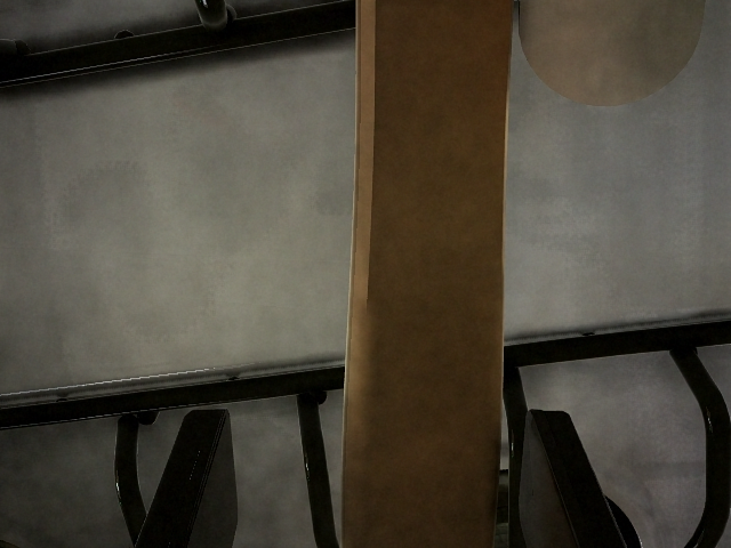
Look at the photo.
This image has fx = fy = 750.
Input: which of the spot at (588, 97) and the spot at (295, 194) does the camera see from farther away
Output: spot at (295, 194)
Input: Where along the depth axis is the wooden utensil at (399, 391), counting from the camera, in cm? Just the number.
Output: 10.2
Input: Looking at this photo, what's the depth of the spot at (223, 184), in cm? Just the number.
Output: 21.3
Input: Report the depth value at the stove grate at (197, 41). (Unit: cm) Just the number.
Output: 19.4
